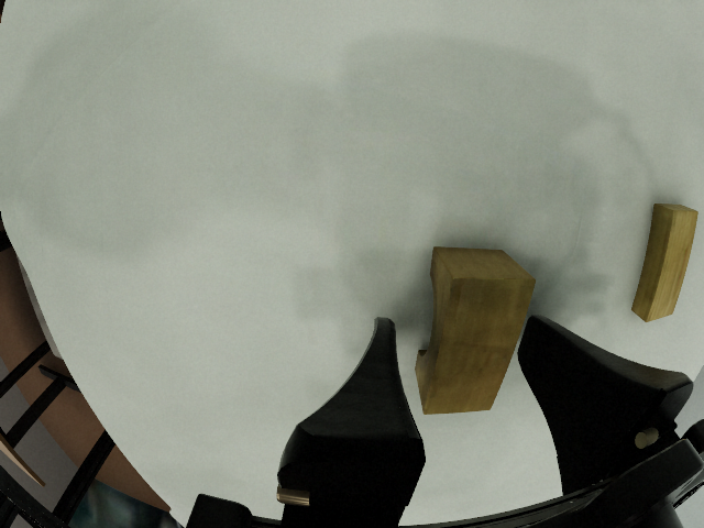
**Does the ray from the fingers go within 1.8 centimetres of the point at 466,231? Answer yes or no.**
no

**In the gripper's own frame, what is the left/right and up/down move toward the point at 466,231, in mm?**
1 to the left, 39 up

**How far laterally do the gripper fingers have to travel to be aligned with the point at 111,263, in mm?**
163 to the left

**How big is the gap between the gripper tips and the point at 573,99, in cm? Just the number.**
10.6

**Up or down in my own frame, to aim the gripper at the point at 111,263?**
up

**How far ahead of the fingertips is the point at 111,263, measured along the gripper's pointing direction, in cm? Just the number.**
1.1

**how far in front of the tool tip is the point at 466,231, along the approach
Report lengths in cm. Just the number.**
1.1

